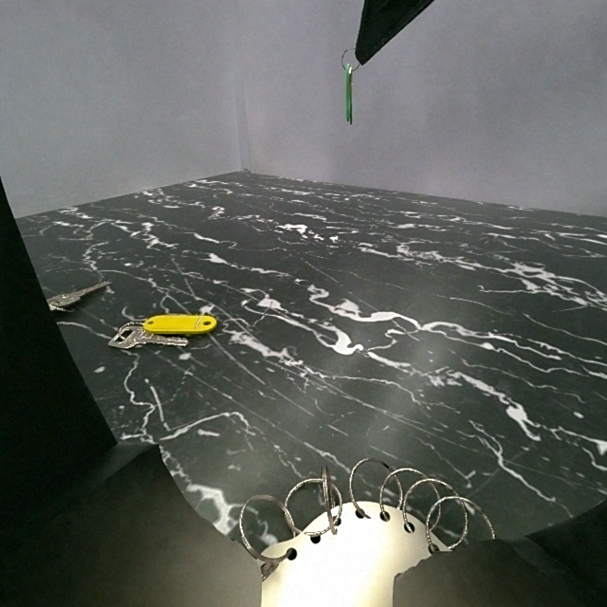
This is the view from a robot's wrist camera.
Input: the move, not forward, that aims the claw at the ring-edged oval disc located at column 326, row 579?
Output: Right 0.3 centimeters; down 3.2 centimeters
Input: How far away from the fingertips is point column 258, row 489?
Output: Approximately 7.1 centimeters
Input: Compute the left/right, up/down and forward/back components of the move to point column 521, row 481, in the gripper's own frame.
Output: Right 8.6 centimeters; down 1.7 centimeters; forward 6.7 centimeters
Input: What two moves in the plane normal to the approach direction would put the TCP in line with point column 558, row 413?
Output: Right 12.4 centimeters; up 0.2 centimeters
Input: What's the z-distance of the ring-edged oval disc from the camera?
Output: Approximately 11.1 centimeters
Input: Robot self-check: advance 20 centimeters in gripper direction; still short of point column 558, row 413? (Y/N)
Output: N
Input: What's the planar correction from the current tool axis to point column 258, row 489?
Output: Left 2.3 centimeters; down 1.9 centimeters
